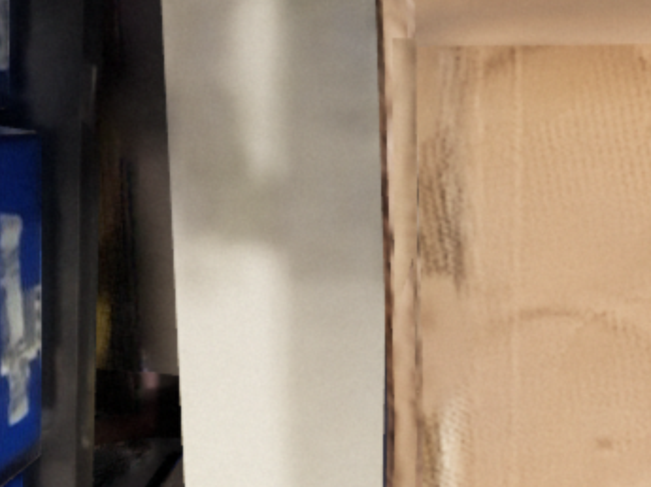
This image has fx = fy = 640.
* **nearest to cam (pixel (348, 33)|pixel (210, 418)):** pixel (348, 33)
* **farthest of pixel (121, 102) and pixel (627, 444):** pixel (121, 102)
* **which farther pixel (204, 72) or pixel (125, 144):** pixel (125, 144)
